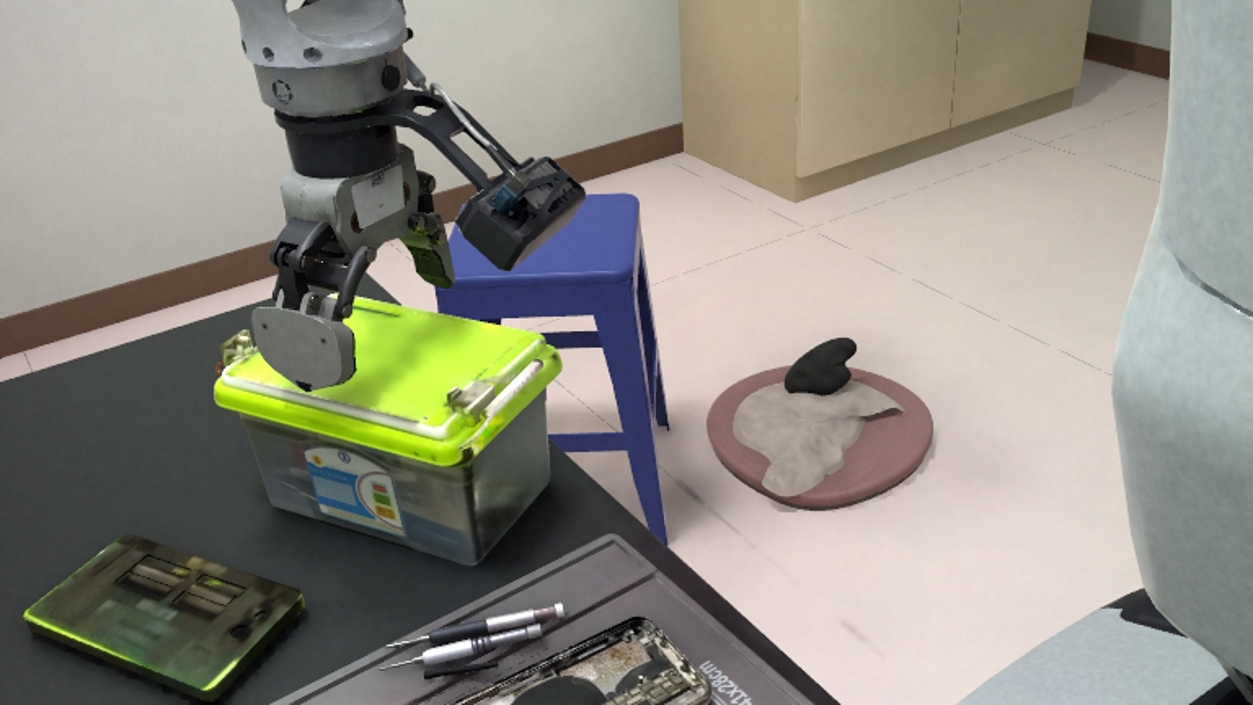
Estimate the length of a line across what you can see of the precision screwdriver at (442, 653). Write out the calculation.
Physical span ≈ 8.7 cm
Opposite edges: (378, 670), (541, 629)
Span in the image = √((541 - 378)² + (670 - 629)²) = 168 px
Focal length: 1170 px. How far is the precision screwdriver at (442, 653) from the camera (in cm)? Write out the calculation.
Depth = focal length · physical span / span in the image = 1170 · 8.7 / 168 = 60.6 cm
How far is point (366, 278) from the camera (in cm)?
101.9
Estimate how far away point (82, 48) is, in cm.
224.5
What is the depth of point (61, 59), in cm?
223.3
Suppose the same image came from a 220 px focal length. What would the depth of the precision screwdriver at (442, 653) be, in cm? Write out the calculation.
Depth = focal length · physical span / span in the image = 220 · 8.7 / 168 = 11.4 cm
